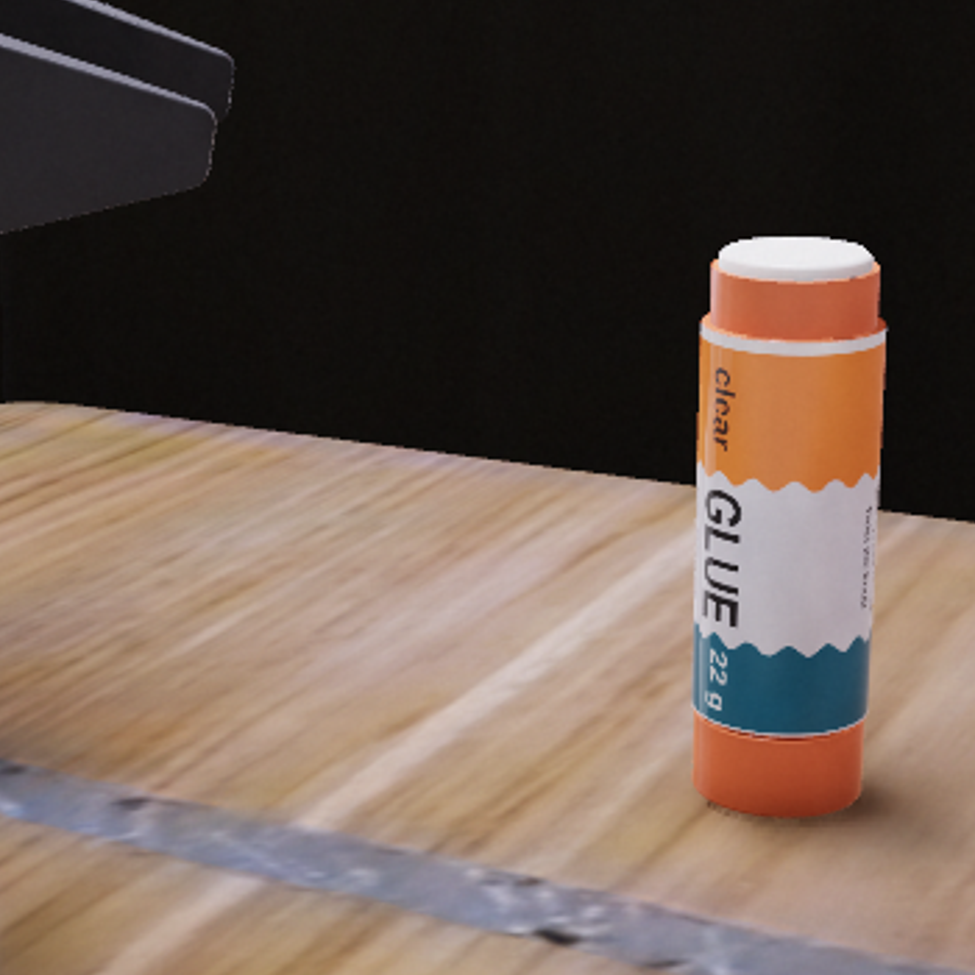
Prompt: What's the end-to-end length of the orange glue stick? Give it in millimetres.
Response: ~92 millimeters

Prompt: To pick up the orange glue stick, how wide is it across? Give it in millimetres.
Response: ~28 millimeters

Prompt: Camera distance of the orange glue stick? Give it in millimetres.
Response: ~381 millimeters

